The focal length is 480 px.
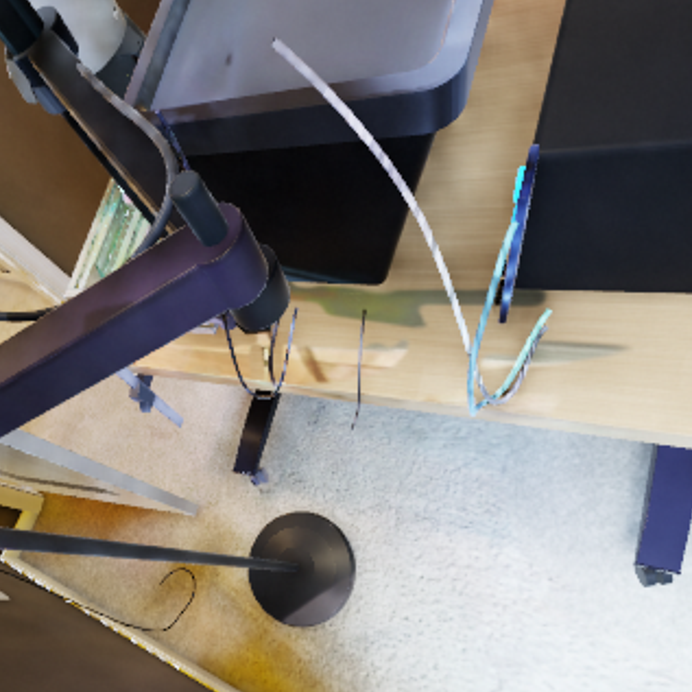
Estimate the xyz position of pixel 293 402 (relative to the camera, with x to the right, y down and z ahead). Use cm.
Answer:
(-16.7, 19.0, 137.9)

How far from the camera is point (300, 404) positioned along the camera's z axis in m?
1.371

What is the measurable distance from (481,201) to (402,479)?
77.2 centimetres

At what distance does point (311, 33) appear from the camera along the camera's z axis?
0.447 m

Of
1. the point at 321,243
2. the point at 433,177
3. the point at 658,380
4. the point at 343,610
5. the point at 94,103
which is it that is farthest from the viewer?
the point at 343,610

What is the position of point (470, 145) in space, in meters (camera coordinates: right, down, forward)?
(0.123, -0.200, 0.655)

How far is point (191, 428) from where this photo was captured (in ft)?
4.601

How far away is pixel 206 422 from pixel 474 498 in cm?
78.9

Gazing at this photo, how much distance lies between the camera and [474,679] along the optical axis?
946 millimetres

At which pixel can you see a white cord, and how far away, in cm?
[321,86], 31.8 cm

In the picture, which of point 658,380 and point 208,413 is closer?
point 658,380

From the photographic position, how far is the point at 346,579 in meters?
1.050

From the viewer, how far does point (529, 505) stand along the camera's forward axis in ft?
3.694

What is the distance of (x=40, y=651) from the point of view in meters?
0.745

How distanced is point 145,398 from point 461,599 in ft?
2.774

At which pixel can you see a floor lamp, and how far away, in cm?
[302,579], 105.9 cm

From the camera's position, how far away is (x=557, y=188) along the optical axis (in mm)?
434

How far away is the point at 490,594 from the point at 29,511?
1.403m
